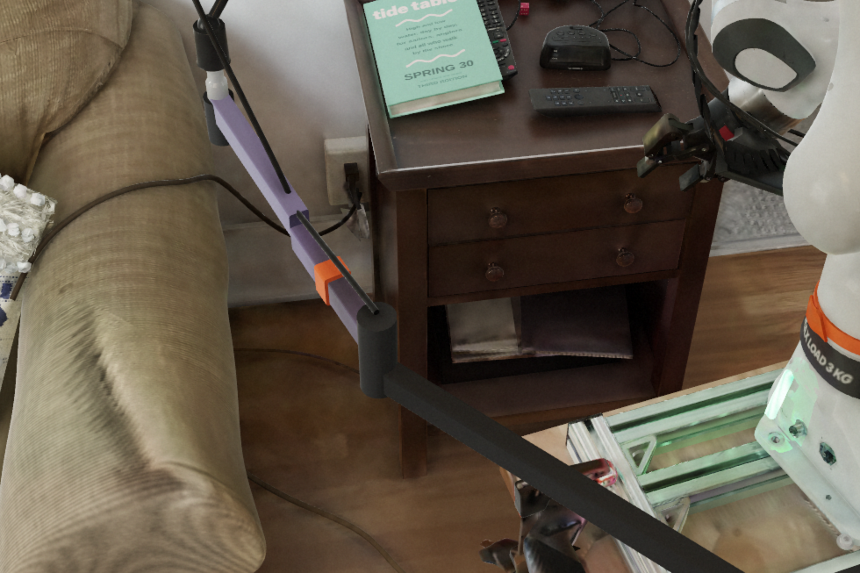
Operator: Report the longest visible dimension of the black alarm clock. Give it in meters. Leave out the unit.
Robot: 0.10
Operator: Estimate the camera's range to the magazine at (513, 354). Give it in meters. Leave out the unit.
Robot: 2.13
Operator: What's the camera's distance to the black alarm clock? Give it in meters. Leave out the unit.
Robot: 1.89
Operator: Give an estimate of the distance between the remote at (582, 105) and the black alarm clock at (584, 52). Give it in meters. Leave out the unit.
Robot: 0.11
Operator: Give me the direct distance from the mint green book at (422, 25) to the magazine at (513, 354). Give it in meters. Leave out the unit.
Robot: 0.55
